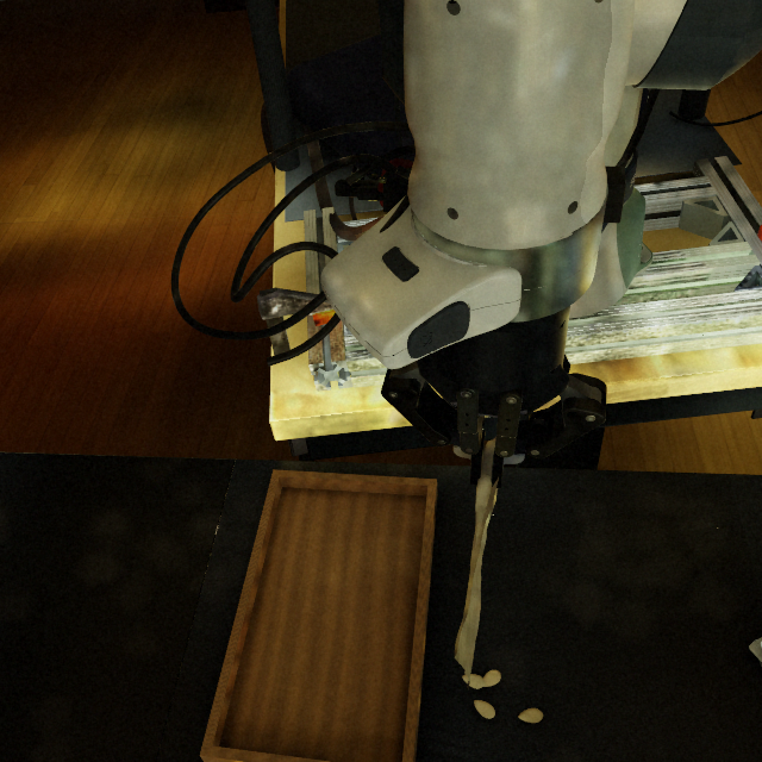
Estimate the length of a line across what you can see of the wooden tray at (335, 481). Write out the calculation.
Actual span ≈ 14.3 cm
Edge pixels: (279, 478), (427, 487)
Span in pixels = √((427 - 279)² + (487 - 478)²) = 148 px
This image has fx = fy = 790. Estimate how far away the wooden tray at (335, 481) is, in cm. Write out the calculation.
Distance from the camera = focal length × actual span / span in pixels = 790 × 14.3 / 148 = 76.3 cm
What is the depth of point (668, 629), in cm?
64.8
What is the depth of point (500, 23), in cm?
26.5
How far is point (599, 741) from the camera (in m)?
0.60
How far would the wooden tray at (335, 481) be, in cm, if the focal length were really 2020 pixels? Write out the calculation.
Distance from the camera = focal length × actual span / span in pixels = 2020 × 14.3 / 148 = 195.2 cm
